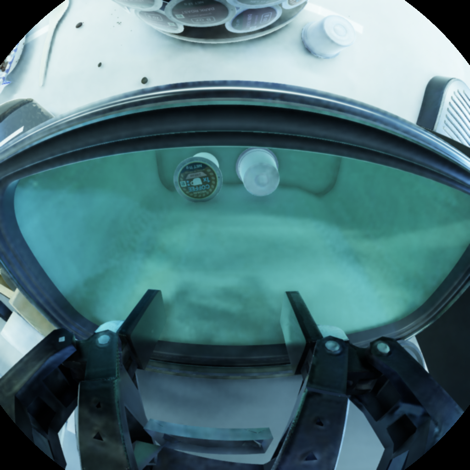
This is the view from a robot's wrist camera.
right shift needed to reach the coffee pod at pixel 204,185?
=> no
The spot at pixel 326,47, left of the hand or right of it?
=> right
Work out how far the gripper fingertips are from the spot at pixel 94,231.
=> 0.096 m
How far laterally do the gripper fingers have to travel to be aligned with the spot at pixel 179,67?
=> left: 0.054 m
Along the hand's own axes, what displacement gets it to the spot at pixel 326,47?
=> right: 0.098 m; up: 0.212 m; forward: 0.074 m
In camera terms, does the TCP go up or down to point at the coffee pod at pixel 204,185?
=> up
